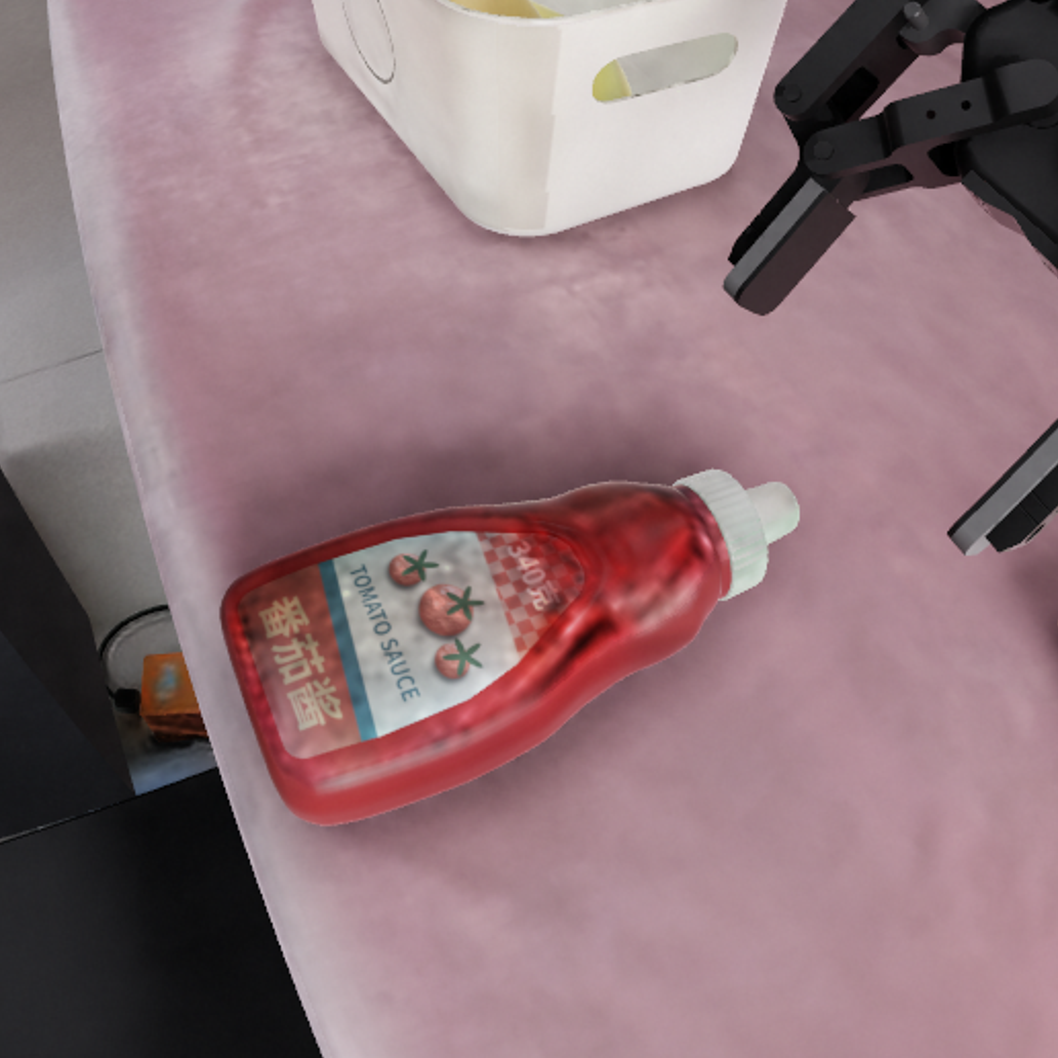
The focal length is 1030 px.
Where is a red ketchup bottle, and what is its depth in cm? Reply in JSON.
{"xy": [417, 687], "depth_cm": 25.5}
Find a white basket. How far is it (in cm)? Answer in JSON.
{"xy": [679, 25], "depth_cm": 36.0}
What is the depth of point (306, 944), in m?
0.24
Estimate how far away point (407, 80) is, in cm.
41.9
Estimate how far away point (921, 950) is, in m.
0.24
